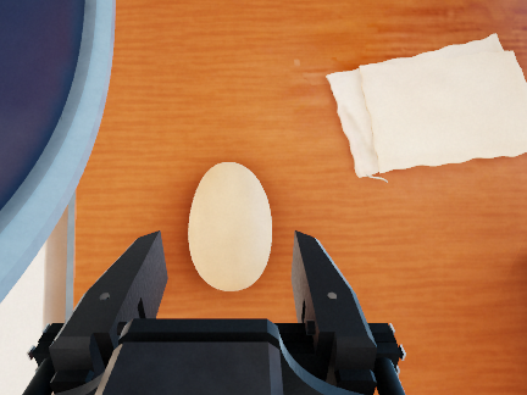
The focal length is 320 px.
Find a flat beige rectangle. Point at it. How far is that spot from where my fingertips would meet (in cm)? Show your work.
Where the fingertips would meet: pixel (228, 255), depth ≈ 13.1 cm
Flat beige rectangle: pixel (397, 109), depth ≈ 19.5 cm
Ahead = object depth − fingertip depth = 19.5 − 13.1 = 6.4 cm
Right of the fingertips ≈ 10.0 cm
Down from the fingertips ≈ -7.9 cm
Total distance = √(ahead² + right² + down²) = √(6.4² + 10.0² + (-7.9)²) = 14.3 cm
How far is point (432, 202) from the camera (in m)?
0.190
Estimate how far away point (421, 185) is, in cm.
19.2
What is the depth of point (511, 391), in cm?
17.3
